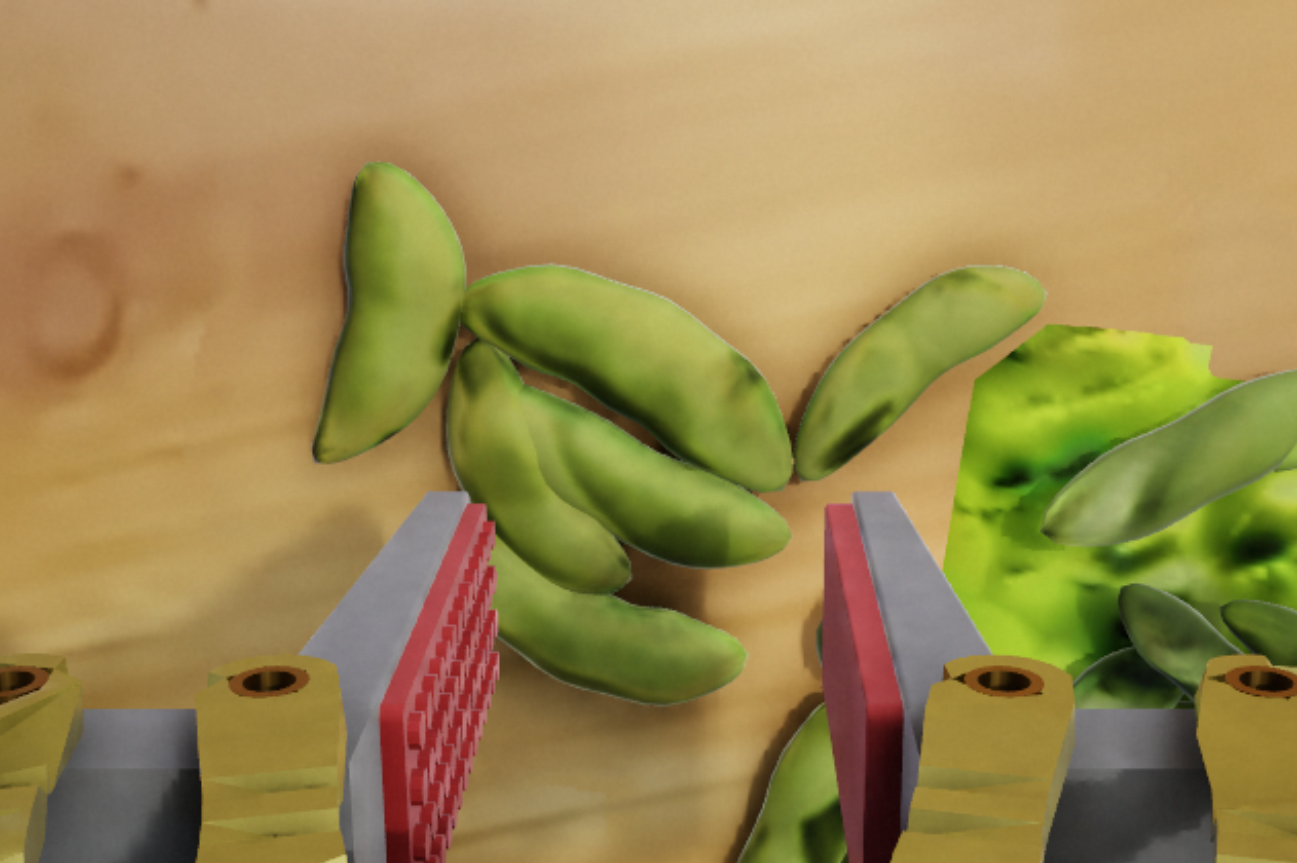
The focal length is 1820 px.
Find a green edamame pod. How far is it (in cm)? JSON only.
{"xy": [395, 319], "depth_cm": 23.8}
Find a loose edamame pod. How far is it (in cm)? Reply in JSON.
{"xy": [940, 335], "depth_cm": 24.1}
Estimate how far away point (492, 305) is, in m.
0.239
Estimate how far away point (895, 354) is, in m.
0.242
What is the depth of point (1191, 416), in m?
0.243
